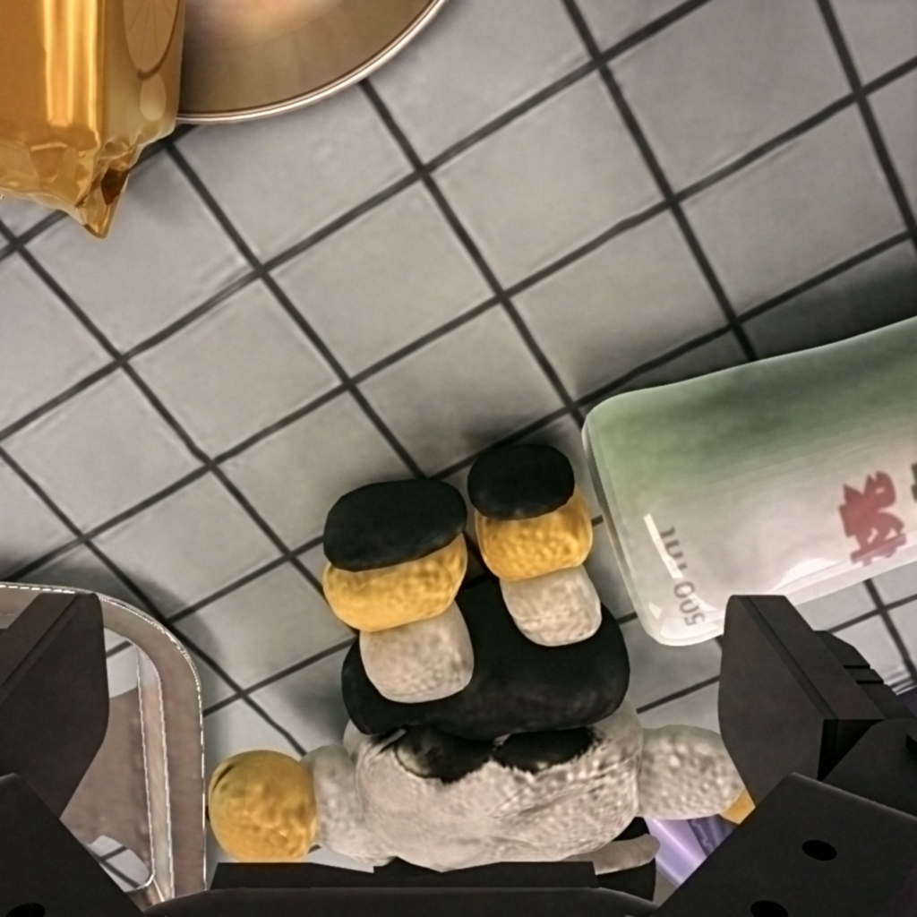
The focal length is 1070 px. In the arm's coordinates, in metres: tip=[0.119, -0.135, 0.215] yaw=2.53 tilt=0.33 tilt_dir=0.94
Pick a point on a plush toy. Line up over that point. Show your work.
Plush toy: at (506, 693)
Going straight down, the gripper lands at: (428, 274)
Gap right in the image ≈ 0.020 m
Gap up in the image ≈ -0.092 m
Image right, in the arm's axes = (cos(yaw), sin(yaw)) = (cos(2.53), sin(2.53)) = (-0.819, 0.574)
Image up, in the arm's axes = (-sin(yaw), cos(yaw)) = (-0.574, -0.819)
Move = gap right * image right + gap up * image up = 0.020 * (-0.819, 0.574) + (-0.092) * (-0.574, -0.819) = (0.036, 0.087) m
New position = tip + move = (0.119, -0.135) + (0.036, 0.087) = (0.155, -0.048) m
Length of the move = sqrt(0.036^2 + 0.087^2) = 0.094 m
Lined up before the move (within 0.02 m)? 0.094 >= 0.02, so no
